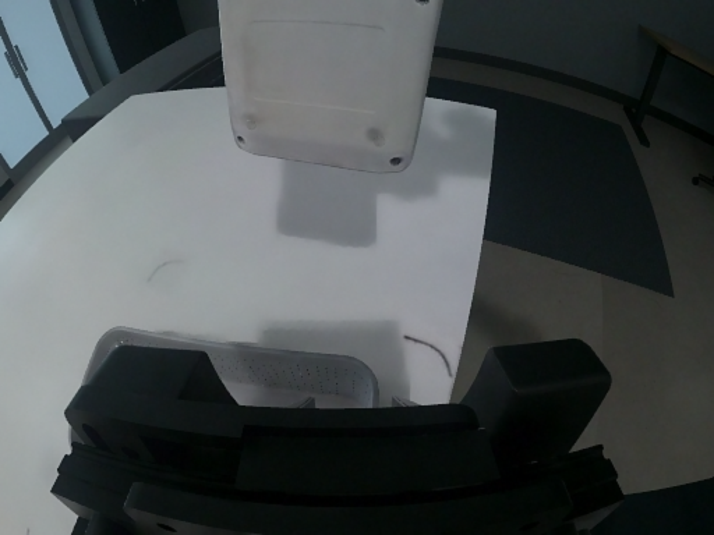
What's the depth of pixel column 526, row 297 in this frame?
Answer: 110.2 cm
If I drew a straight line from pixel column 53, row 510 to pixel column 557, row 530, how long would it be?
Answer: 34.2 cm
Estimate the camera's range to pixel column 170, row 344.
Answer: 18.8 cm
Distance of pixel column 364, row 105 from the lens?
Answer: 12.4 cm
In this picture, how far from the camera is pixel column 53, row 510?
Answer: 15.3 cm
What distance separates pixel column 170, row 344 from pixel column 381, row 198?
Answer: 22.7 cm
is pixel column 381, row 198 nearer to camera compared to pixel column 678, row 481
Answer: Yep
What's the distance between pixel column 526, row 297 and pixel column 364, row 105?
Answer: 115.1 cm
